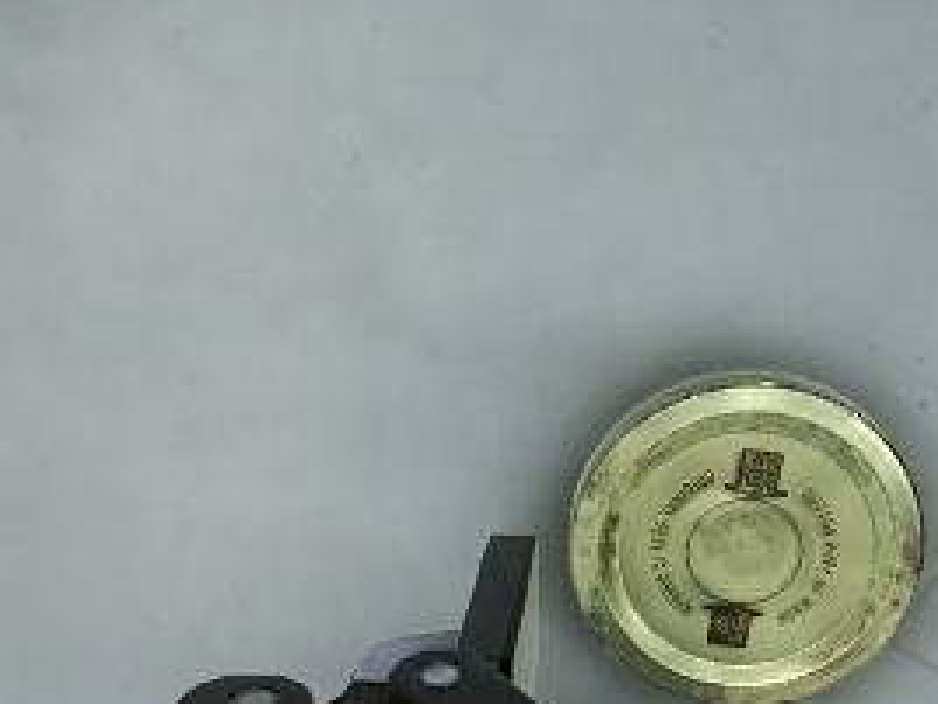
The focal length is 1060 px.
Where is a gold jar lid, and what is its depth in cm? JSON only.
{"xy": [736, 579], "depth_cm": 19.7}
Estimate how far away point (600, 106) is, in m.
0.180
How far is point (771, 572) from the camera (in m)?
0.197
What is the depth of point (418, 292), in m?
0.192
